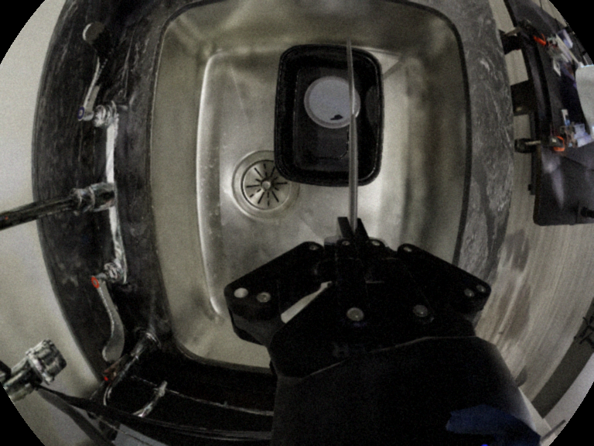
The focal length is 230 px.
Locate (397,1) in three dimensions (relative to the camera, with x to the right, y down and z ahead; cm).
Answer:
(12.7, -28.1, 17.8)

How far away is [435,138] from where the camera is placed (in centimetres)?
29.9

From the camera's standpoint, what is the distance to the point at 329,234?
39.3 centimetres

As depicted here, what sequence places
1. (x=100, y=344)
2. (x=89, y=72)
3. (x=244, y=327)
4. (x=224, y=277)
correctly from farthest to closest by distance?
(x=224, y=277) → (x=100, y=344) → (x=89, y=72) → (x=244, y=327)

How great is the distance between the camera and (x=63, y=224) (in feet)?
0.63

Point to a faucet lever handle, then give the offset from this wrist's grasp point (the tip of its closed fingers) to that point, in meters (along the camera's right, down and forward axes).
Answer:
[103,54], offset (-0.246, -0.186, -0.034)

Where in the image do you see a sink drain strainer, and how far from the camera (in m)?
(267, 184), 0.388 m

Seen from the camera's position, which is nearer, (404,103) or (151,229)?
(151,229)

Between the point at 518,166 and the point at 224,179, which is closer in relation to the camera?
the point at 224,179

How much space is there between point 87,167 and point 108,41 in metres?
0.18

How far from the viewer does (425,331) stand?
0.07 m

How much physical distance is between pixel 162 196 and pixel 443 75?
0.44 m

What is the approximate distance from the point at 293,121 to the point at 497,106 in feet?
1.01

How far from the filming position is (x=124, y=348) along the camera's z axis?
292 millimetres

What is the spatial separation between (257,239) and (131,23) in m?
0.43

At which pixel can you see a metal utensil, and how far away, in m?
(353, 178), 0.154 m

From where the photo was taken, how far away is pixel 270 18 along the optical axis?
250 mm

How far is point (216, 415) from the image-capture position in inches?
8.49

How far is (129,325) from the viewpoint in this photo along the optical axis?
30.0 centimetres

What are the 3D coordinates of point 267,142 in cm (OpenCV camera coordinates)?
(-4.9, -13.4, 36.6)
